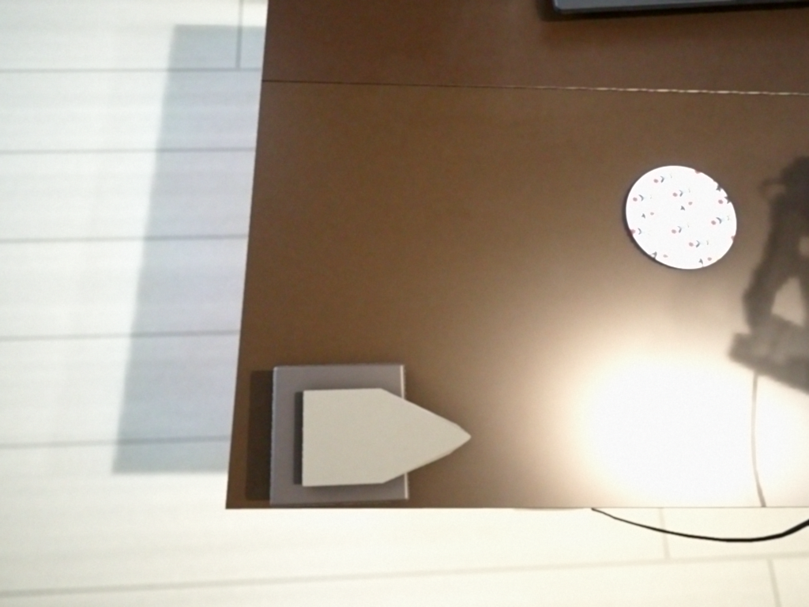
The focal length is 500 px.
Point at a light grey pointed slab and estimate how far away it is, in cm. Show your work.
Location: (379, 438)
Opposite edges: (303, 438), (467, 433)
Apparent size = √((467 − 303)² + (438 − 433)²) = 164 px
Real size ≈ 11.7 cm
Distance = focal length × real size ÷ apparent size = 500 × 11.7 ÷ 164 = 35.7 cm
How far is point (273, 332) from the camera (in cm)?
42.1
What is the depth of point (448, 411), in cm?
41.1
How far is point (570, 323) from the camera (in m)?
0.43
